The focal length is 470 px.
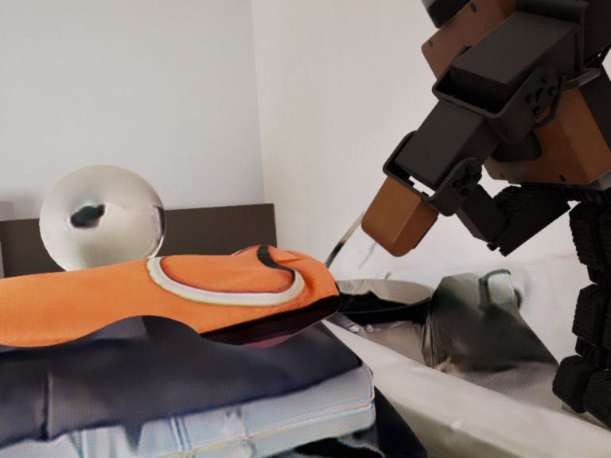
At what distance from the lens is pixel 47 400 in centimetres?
25.3

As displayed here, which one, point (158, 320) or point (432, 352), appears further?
point (432, 352)

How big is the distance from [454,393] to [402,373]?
0.057m

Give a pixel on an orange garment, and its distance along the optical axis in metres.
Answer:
(189,292), 0.332 metres

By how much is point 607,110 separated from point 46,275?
1.223 feet

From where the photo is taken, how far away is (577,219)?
30.7 centimetres

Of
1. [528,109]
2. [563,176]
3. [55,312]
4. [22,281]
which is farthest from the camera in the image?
[22,281]

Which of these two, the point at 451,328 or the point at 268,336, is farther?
the point at 451,328

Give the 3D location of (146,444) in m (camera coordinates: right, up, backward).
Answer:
(-0.087, -0.118, -0.259)

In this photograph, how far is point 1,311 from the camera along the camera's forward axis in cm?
29.6

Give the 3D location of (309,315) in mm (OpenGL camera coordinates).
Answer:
(3, -57, -315)

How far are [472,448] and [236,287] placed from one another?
0.273m

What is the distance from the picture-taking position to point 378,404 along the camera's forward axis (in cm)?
37.3

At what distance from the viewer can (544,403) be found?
1.673ft

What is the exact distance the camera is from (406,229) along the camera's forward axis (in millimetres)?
213

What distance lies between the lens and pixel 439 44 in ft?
1.070

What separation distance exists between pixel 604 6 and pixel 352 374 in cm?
23.9

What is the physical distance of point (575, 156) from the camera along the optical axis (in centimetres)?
25.1
